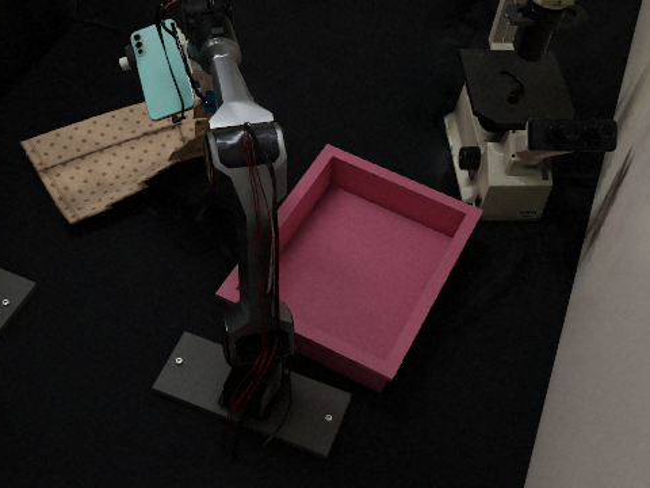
Please tell me whether the tub near (371, 282) or the point at (574, 130) is farther from the camera.
A. the point at (574, 130)
B. the tub near (371, 282)
Answer: B.
For the point at (454, 39) and the point at (49, 252), how much farther from the camera is the first?
A. 0.4 m
B. 0.2 m
Answer: A.
If you stretched a string from the point at (375, 11) straight to the tub near (371, 282), how long would it be?
A. 0.2 m
B. 0.7 m
C. 0.3 m
D. 0.5 m
Answer: B.
camera to the point at (446, 189) distance pls
A. 1.7 m
B. 3.6 m
Answer: A.
i need the depth for the point at (375, 11)
A. 2.0 m
B. 0.9 m
Answer: A.
Find the distance between the point at (171, 336) and the camera.
A. 0.8 m
B. 1.4 m
Answer: B.
Report the point-to-point distance between the point at (171, 336) and the point at (49, 252). Use meters. A rough figure will do.
Answer: 0.3 m
